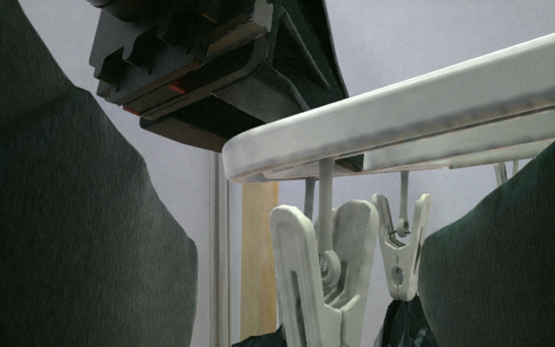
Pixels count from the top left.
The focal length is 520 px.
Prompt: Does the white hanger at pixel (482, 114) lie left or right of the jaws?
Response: Right

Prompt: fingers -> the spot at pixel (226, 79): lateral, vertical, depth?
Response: Left: 2.1 cm / up: 1.5 cm / forward: 6.4 cm

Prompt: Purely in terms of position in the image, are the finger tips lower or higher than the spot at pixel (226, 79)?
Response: Lower

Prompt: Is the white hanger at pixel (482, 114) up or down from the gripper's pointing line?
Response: Up

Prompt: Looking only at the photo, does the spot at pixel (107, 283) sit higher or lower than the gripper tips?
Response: Lower

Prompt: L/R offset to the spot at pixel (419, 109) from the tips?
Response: Right: 2.4 cm

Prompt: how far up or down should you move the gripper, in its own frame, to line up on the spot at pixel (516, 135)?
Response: Down: 1.1 cm

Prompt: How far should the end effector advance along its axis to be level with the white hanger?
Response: 1.1 cm

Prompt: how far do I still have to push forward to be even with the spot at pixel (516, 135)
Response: 8.8 cm

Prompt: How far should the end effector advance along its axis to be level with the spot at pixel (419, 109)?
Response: 1.9 cm

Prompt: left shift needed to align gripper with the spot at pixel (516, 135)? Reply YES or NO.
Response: NO

